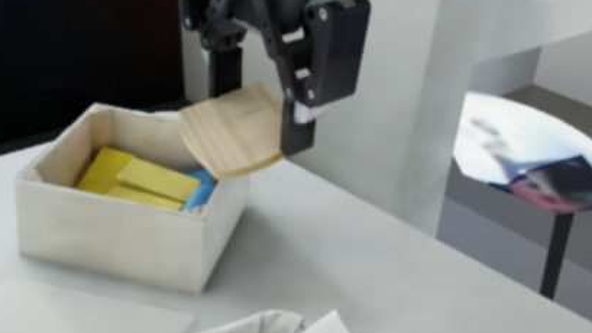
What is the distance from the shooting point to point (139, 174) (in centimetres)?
61.6

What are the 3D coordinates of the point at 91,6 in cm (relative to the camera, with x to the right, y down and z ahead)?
(-32.7, -25.6, 129.1)

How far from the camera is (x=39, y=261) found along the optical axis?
55.8cm

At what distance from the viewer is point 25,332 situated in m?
0.49

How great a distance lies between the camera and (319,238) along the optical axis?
0.62 metres

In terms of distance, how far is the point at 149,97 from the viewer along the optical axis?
141.9cm

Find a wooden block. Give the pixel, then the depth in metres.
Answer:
[235,128], 0.494 metres

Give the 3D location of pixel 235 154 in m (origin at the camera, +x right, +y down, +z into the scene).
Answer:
(-0.036, -0.007, 0.477)

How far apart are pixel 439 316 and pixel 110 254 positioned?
0.23 meters

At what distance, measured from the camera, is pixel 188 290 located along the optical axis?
541 millimetres

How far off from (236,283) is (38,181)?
0.15m

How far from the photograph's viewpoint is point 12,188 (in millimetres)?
639

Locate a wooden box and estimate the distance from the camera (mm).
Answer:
(57, 215), 535 mm

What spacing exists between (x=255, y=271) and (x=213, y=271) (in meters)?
0.03

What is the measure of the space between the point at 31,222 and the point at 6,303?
0.06 m

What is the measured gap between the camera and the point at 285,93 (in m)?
0.45
